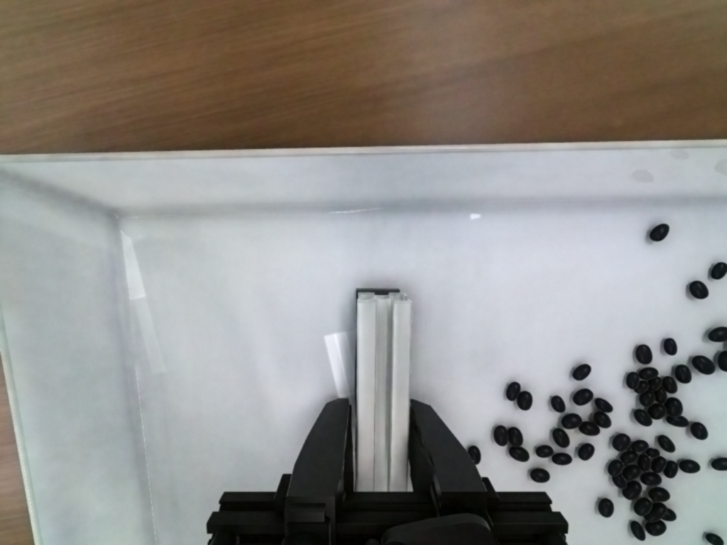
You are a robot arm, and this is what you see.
line length the silver aluminium profile bar at <376, 430> to the spot at pixel <681, 177>: 14.8 centimeters.
sensor-to-spot at pixel <91, 487> distance: 11.2 centimeters.
camera range to the silver aluminium profile bar at <376, 430>: 10.8 centimeters.
measured depth of the spot at pixel <188, 113>: 11.5 centimeters.
